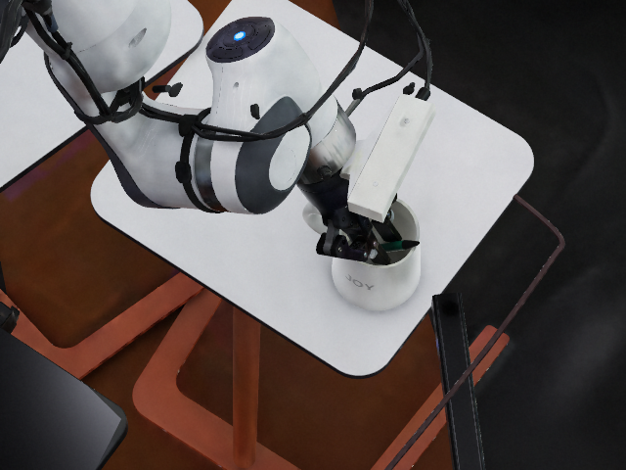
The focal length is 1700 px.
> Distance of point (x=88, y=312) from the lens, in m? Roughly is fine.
2.6 meters.
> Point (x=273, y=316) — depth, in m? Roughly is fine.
1.9 meters.
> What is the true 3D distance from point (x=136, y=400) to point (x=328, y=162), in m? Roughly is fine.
0.9 meters.
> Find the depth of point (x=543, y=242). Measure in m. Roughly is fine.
2.6 meters.
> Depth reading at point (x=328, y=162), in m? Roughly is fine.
1.7 meters.
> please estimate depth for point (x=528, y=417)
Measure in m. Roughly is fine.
2.5 meters.
